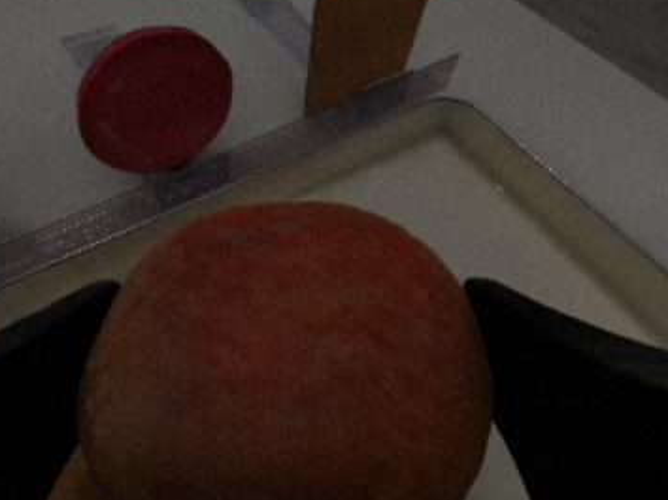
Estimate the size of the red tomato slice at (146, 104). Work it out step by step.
True span ≈ 7.7 cm
Opposite edges: (95, 156), (209, 42)
Apparent span = √((209 - 95)² + (156 - 42)²) = 161 px
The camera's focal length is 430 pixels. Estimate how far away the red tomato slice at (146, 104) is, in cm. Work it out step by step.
Depth = focal length · true span / apparent span = 430 · 7.7 / 161 = 20.6 cm
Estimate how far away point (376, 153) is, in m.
0.27
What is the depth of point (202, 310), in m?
0.09
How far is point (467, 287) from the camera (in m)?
0.11
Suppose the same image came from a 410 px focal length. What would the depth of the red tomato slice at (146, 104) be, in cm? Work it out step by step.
Depth = focal length · true span / apparent span = 410 · 7.7 / 161 = 19.6 cm
